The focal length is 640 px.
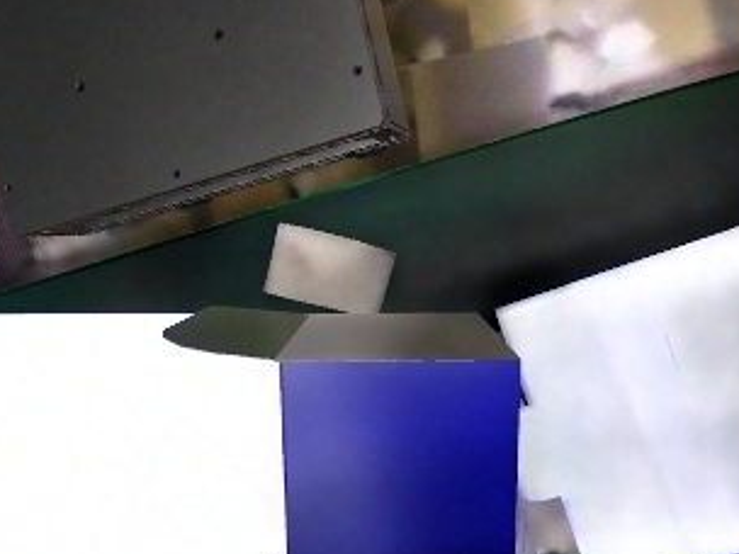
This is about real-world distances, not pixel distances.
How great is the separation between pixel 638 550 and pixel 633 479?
3.0 cm

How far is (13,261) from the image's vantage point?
3.919 feet

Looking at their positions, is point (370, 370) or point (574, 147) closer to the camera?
point (370, 370)

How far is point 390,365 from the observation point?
0.471 ft

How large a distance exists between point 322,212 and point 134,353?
159mm

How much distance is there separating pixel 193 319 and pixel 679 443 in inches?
7.51

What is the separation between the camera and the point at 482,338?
0.549ft

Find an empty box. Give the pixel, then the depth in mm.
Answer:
(701, 460), 244 mm

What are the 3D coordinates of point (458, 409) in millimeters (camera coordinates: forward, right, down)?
(144, 20, 31)

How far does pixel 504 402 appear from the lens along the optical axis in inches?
5.66

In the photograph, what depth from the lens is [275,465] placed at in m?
0.22

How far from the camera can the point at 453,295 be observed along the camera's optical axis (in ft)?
1.12

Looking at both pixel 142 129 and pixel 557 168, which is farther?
pixel 142 129

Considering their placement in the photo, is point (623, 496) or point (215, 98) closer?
point (623, 496)

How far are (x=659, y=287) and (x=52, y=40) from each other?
0.78m

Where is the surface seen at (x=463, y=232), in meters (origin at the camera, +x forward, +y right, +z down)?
(0.337, 0.049, -0.022)

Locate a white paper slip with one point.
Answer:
[334, 261]

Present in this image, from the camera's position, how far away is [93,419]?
0.732ft

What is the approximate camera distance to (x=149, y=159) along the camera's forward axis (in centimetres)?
76.7
